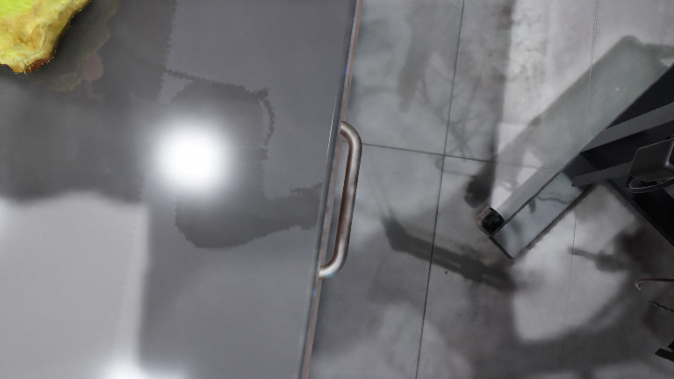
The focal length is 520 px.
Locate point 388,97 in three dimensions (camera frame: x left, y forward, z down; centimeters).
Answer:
(-11.5, 117.4, -20.5)

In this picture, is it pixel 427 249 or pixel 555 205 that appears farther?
pixel 427 249

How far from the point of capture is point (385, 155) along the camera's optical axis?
1161mm

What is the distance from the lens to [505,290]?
1.13 meters

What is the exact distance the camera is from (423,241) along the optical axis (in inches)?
44.94

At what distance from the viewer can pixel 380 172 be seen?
1.16 m

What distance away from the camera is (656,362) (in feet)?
3.64

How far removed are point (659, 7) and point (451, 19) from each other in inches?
18.54

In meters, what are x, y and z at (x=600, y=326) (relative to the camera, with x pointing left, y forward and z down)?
(-0.563, 1.119, 0.293)

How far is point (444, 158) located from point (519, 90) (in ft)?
0.75

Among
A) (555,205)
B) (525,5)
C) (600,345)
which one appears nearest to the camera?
(555,205)

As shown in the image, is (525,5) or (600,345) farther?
(525,5)

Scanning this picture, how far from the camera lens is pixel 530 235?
3.414ft

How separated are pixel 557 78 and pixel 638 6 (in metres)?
0.25

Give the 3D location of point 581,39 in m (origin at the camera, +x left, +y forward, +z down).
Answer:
(-0.551, 1.182, -0.339)

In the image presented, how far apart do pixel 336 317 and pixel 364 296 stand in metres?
0.07

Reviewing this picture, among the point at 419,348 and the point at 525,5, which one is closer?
the point at 419,348

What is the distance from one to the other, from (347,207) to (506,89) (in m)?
0.95

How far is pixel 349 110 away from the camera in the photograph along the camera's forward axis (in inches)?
46.15

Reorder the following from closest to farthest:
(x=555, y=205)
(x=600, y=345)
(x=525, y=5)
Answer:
(x=555, y=205) < (x=600, y=345) < (x=525, y=5)

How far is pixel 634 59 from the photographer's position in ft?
3.86

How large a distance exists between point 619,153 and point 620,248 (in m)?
0.30

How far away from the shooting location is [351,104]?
1173 mm
